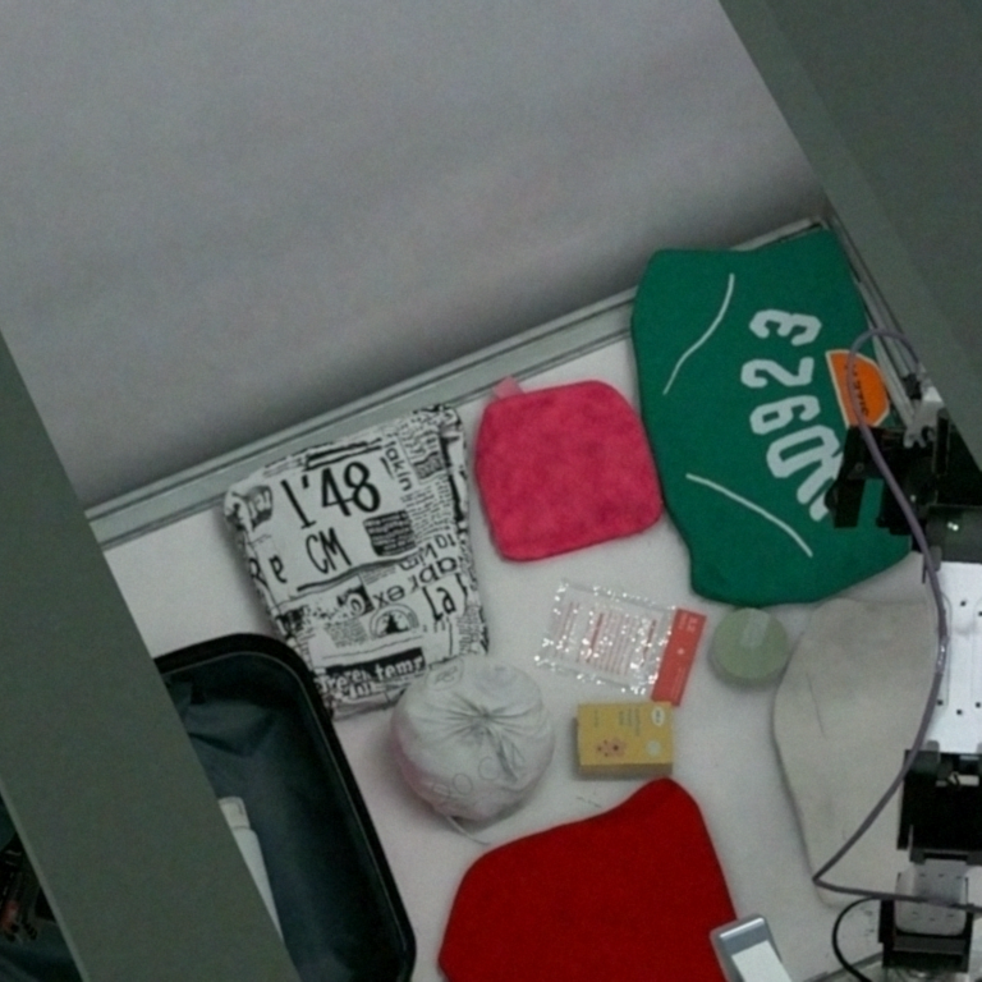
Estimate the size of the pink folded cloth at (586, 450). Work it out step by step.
True size ≈ 17.7 cm
Edges: (477, 481), (645, 434)
Apparent size = √((645 − 477)² + (481 − 434)²) = 174 px
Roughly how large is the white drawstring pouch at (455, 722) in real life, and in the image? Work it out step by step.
True size ≈ 15.9 cm
Edges: (409, 686), (536, 786)
Apparent size = √((536 − 409)² + (786 − 686)²) = 162 px
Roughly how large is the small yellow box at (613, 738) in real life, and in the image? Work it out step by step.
True size ≈ 9.3 cm
Edges: (577, 740), (672, 737)
Apparent size = √((672 − 577)² + (740 − 737)²) = 95 px
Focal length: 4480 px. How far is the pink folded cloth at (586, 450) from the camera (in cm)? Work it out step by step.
Depth = focal length × true size / apparent size = 4480 × 17.7 / 174 = 455.7 cm
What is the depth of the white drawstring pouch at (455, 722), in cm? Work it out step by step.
Depth = focal length × true size / apparent size = 4480 × 15.9 / 162 = 439.7 cm
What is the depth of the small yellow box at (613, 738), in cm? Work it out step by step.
Depth = focal length × true size / apparent size = 4480 × 9.3 / 95 = 438.6 cm
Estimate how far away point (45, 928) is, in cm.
437.1
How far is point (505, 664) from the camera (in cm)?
435.3
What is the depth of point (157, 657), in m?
4.37
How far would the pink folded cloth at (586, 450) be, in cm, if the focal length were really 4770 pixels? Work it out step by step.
Depth = focal length × true size / apparent size = 4770 × 17.7 / 174 = 485.2 cm
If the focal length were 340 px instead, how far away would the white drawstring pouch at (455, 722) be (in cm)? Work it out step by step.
Depth = focal length × true size / apparent size = 340 × 15.9 / 162 = 33.4 cm
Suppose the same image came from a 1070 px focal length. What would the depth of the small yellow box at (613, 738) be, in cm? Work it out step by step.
Depth = focal length × true size / apparent size = 1070 × 9.3 / 95 = 104.7 cm
